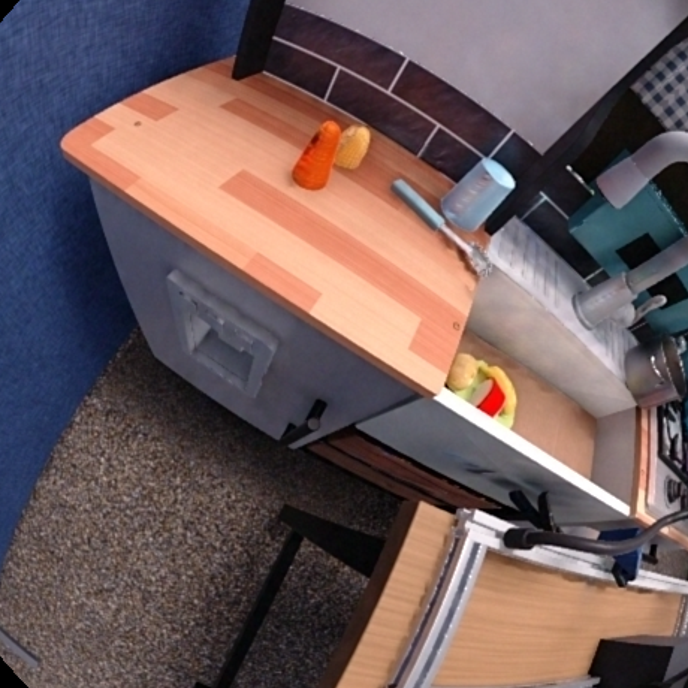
Would you say the tap spout near (624, 187) or the spot at (636, 274) is farther from the camera?
spot at (636, 274)

Please report the distance between the lens and the spot at (154, 192). In cm, please.
20.8

Distance of the silver metal pot near (660, 380) from the lens, in cm?
28.0

From where the camera sits, does the orange carrot near (311, 169) lie nearer than the spot at (320, 105)? True or false?
true

What's the camera's distance to the spot at (509, 358), in cm?
39.7

What's the distance from my viewpoint to the spot at (624, 281), in cm?
27.6

